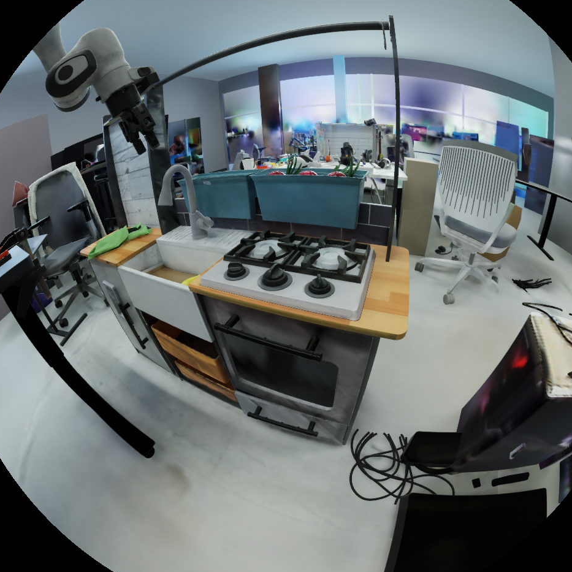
Estimate how far from the lens the office chair at x=66, y=227 is. Measure in m.
1.276 metres

Depth of the point at x=312, y=480 from the viewer, in m?
0.557 metres

Answer this for the image: the stove knob at x=268, y=279 closer to the camera than the grey tap at x=170, y=171? Write 1 for yes and 0 for no.
1

For this image, determine the depth of the point at x=55, y=263. Measure in m.
1.025 metres

How far into the scene is the oven drawer at x=260, y=408, counting from the camera, in m?
0.631 metres

Figure out whether the point at x=323, y=409 or the green cloth at x=107, y=243 is nearer the camera.
the point at x=323, y=409

